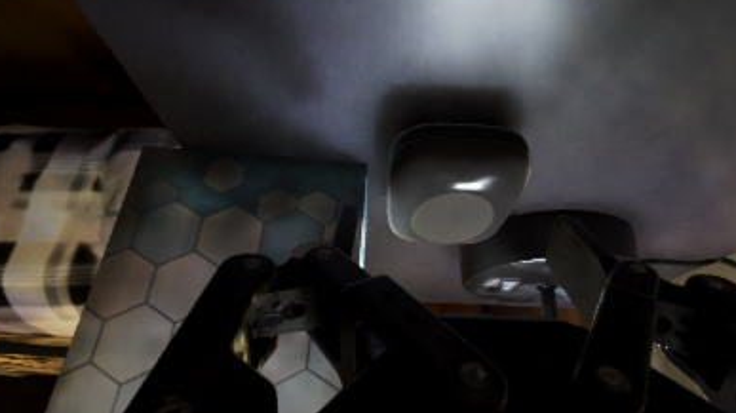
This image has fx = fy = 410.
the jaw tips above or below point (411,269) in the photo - Above.
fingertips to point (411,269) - 19.6 cm.
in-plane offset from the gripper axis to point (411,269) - Left by 0.8 cm; down by 11.9 cm.
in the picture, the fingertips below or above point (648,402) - Above.
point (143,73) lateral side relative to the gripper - Left.
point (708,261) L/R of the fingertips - Right.
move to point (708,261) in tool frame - Right by 22.0 cm; down by 9.0 cm; forward by 11.2 cm.
